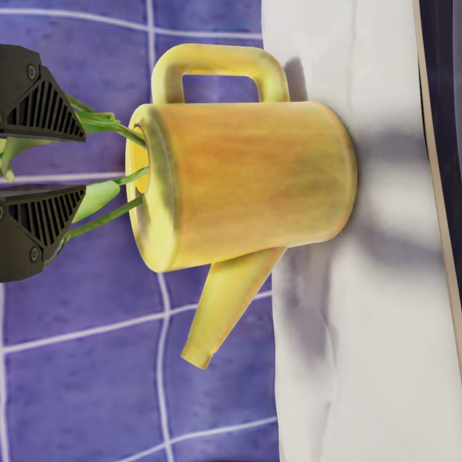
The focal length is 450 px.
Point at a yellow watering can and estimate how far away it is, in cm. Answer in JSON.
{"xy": [224, 208], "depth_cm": 23.3}
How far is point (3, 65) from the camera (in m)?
0.139
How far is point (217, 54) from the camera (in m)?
0.276
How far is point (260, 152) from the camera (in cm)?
24.3
